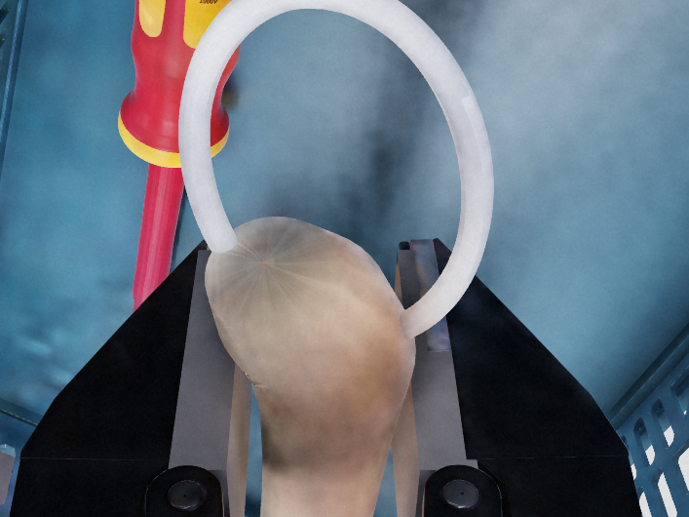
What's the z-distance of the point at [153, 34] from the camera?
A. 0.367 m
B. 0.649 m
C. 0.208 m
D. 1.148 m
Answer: C
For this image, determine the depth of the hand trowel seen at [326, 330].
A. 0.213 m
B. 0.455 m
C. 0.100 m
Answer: C
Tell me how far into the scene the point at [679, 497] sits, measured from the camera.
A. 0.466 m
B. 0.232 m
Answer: B
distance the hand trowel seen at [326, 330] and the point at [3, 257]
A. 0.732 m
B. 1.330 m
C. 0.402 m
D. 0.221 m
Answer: D
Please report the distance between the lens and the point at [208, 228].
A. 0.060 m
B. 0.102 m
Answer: B
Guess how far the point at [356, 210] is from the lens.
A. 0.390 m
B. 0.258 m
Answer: B
